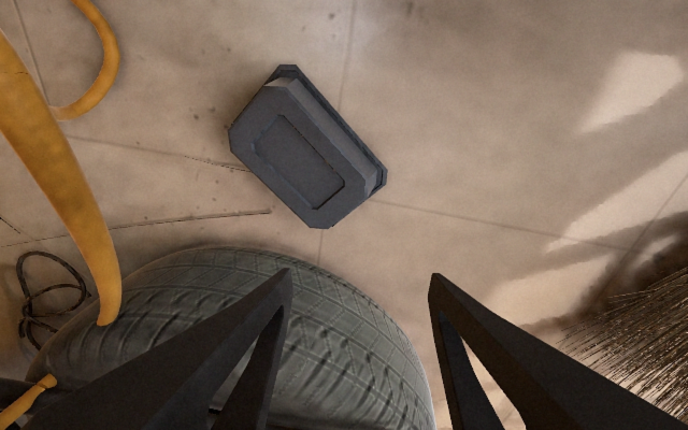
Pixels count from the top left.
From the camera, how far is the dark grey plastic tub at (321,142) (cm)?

About 28.7 cm.

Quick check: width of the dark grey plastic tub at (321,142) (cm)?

Something like 15.9 cm.

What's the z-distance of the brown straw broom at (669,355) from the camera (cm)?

Depth: 31.0 cm.

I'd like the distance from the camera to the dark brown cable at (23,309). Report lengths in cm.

The dark brown cable at (23,309) sits about 55.8 cm away.

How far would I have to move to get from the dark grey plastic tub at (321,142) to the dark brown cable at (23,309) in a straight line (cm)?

About 74.5 cm, straight-line.

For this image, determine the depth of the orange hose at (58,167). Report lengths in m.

The camera is 0.104 m from the orange hose at (58,167).

